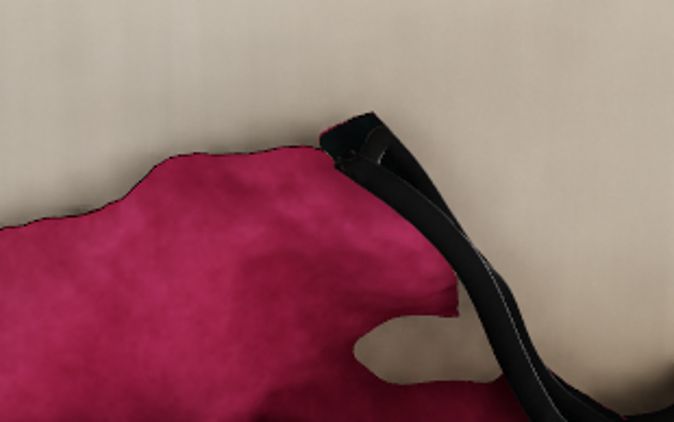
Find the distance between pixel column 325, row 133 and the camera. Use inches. 5.8 in
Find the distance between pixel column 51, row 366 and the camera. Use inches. 5.2 in
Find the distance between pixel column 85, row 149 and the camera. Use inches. 6.0 in
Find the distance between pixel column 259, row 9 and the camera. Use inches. 6.2 in
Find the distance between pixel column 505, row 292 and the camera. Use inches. 6.1 in
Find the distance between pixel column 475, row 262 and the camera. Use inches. 5.5 in
